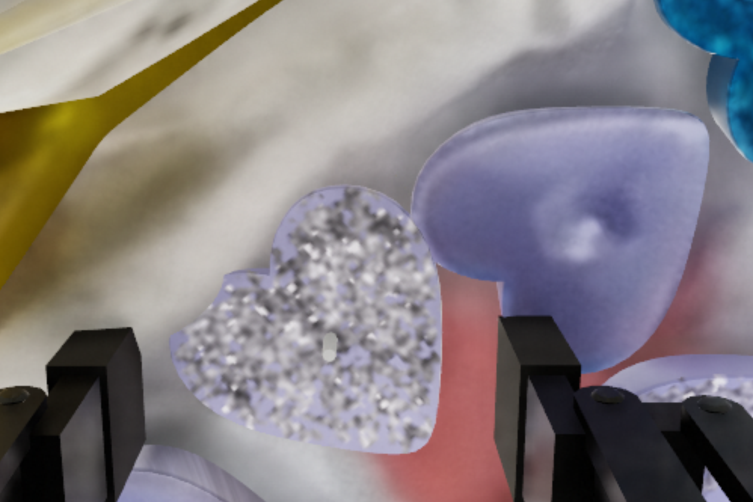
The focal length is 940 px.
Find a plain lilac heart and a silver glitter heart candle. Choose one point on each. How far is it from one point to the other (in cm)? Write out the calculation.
Plain lilac heart: pixel (516, 192), depth: about 12.0 cm
Silver glitter heart candle: pixel (365, 267), depth: about 12.3 cm
Difference across the image: about 2.2 cm
Depth difference = 12.3 - 12.0 = 0.3 cm
Total distance = sqrt(difference across the image^2 + depth difference^2) = sqrt(2.2^2 + 0.3^2) = 2.2 cm
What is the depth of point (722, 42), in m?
0.12
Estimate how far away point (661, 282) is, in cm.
12.2
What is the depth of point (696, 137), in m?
0.12
